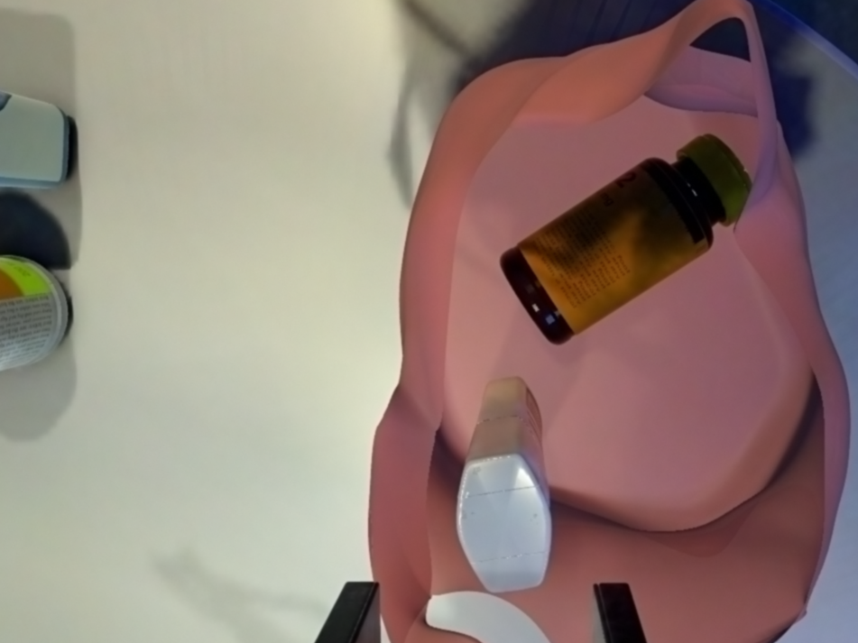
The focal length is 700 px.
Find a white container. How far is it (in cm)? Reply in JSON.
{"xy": [508, 391], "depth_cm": 30.8}
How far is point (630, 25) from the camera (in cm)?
32.9
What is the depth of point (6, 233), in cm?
34.3
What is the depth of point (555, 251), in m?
0.29
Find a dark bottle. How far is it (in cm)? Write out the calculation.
Position in the image: (567, 270)
Edge pixels: (586, 198), (646, 290)
Size in pixels = √((646 - 586)² + (290 - 198)²) = 110 px
Real size ≈ 4.7 cm
Depth = focal length · real size / size in pixels = 700 · 4.7 / 110 = 29.9 cm
